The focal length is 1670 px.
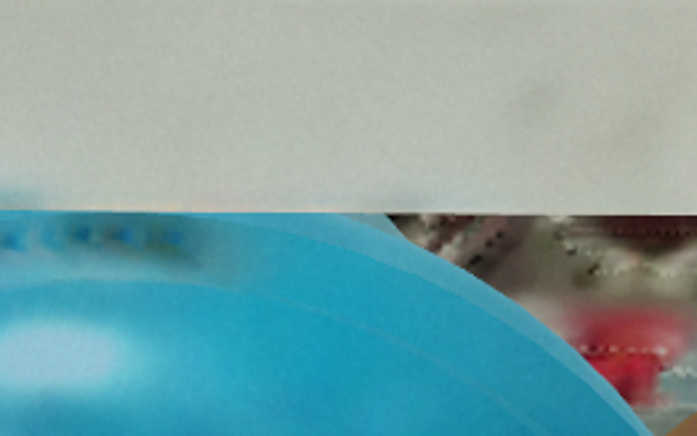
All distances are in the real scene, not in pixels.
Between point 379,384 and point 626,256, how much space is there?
0.310 ft

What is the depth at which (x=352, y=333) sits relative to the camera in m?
0.124

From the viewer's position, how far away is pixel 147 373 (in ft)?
0.403

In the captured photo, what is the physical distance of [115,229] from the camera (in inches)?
4.66

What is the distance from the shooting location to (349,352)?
0.124 metres

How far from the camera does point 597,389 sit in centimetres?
12.8

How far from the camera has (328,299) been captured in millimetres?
121

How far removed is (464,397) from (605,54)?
48 millimetres

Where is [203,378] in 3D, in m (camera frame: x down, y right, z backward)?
(0.012, -0.011, -0.123)

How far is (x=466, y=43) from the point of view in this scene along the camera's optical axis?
8.2 centimetres

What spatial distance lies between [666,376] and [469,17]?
0.144 meters

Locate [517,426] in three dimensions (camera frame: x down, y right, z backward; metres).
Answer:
(0.015, 0.012, -0.127)

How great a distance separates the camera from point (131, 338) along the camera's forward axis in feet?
0.400

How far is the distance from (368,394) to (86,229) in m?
0.024

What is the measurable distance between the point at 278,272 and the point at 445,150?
39 mm

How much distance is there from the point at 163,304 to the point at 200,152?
0.041 m

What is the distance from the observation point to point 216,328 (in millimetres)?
122

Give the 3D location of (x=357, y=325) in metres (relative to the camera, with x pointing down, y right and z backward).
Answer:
(0.008, 0.001, -0.123)
